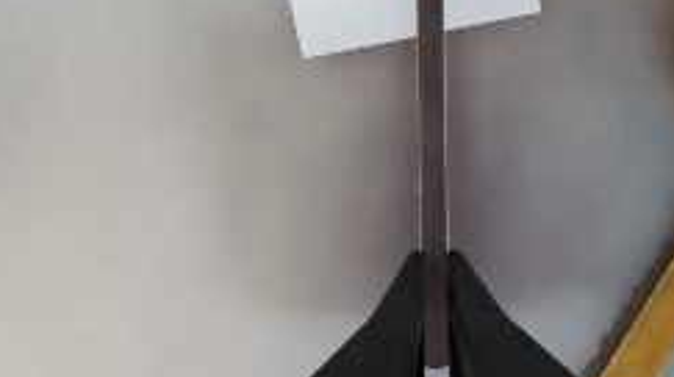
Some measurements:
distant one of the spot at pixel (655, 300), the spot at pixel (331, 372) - The spot at pixel (655, 300).
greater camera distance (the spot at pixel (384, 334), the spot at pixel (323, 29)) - The spot at pixel (323, 29).
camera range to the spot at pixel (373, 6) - 5 in.
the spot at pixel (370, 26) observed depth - 5 in.
